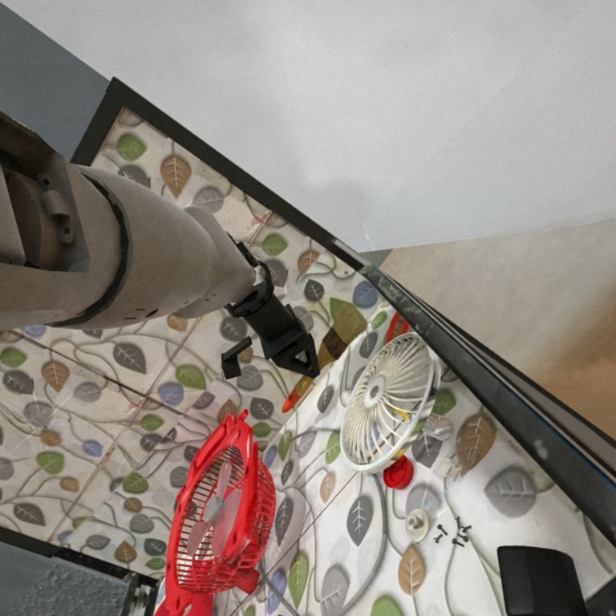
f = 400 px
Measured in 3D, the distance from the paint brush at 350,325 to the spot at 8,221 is 50.1 centimetres.
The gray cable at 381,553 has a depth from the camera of 40.3 centimetres.
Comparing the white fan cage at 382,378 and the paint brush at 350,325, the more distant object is the paint brush.
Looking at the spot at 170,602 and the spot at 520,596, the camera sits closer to the spot at 520,596.
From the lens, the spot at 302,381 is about 63.9 centimetres away.
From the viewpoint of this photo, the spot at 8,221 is 13.5 centimetres away.
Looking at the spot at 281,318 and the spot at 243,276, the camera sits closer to the spot at 243,276.
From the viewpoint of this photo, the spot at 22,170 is 19.4 centimetres away.
